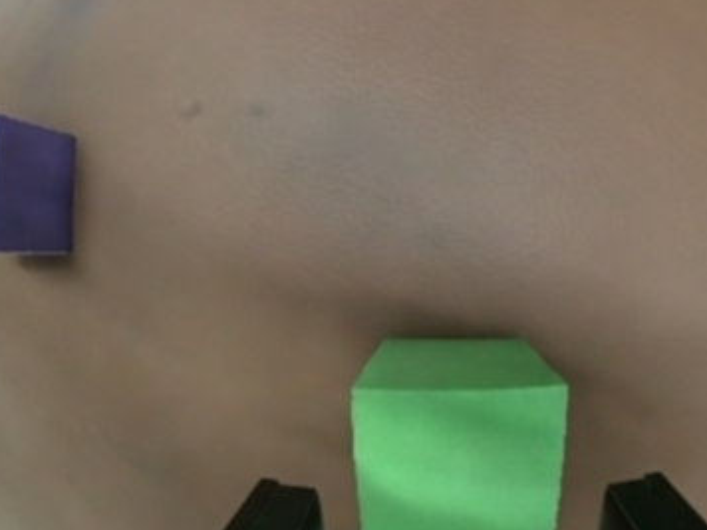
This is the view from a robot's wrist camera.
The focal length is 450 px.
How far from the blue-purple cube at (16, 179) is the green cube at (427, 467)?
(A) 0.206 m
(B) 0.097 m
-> (A)
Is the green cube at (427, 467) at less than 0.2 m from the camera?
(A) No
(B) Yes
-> (B)
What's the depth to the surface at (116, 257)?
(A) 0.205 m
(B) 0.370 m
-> (A)
